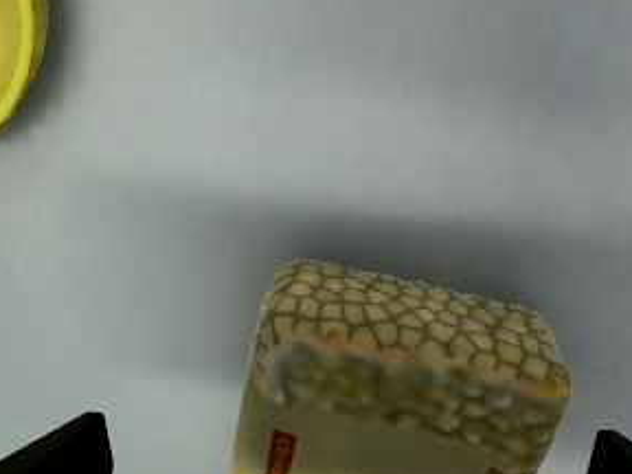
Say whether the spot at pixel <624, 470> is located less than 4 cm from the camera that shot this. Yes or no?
No.
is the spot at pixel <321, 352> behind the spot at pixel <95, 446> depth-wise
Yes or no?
Yes.
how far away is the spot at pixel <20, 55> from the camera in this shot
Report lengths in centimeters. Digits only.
15.4
